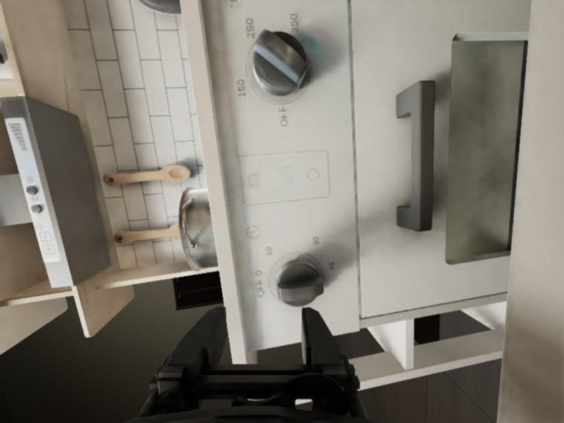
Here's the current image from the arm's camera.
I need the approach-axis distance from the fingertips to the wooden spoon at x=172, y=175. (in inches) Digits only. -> 10.5
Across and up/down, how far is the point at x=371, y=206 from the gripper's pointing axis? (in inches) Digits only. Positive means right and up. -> 3.8, 2.8
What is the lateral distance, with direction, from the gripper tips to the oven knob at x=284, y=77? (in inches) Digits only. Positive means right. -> 0.6
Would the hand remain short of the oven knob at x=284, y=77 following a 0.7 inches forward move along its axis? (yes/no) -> yes
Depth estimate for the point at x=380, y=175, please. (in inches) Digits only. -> 7.3
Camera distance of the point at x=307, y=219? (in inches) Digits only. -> 7.1
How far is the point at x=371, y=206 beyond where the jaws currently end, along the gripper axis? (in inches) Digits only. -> 2.4
